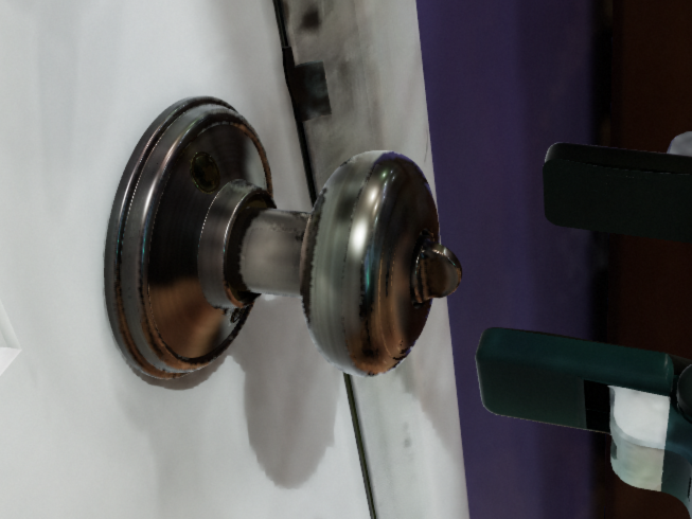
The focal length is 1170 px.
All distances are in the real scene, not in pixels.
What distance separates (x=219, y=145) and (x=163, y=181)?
0.023 m

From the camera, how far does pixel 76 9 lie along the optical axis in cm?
23.2

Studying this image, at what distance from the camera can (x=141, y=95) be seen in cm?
25.8

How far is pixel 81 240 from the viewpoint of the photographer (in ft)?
0.808

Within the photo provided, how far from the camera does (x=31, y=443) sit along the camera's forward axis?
0.243 m

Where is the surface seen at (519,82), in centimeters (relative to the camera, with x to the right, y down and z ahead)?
(8.3, -8.5, 54.8)

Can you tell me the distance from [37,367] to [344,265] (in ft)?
0.212

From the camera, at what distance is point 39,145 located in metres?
0.228

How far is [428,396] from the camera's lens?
0.427 meters

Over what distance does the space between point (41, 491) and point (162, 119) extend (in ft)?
0.274

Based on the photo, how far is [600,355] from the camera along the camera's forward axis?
0.219 m

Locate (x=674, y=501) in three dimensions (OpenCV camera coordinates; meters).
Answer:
(0.263, 0.194, 0.924)

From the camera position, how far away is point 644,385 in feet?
0.704

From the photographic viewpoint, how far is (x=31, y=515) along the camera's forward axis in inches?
9.72

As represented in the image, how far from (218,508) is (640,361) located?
15.1 centimetres

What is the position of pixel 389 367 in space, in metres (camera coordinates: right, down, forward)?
(0.010, 0.024, 0.263)

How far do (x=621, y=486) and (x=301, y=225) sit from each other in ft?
2.412
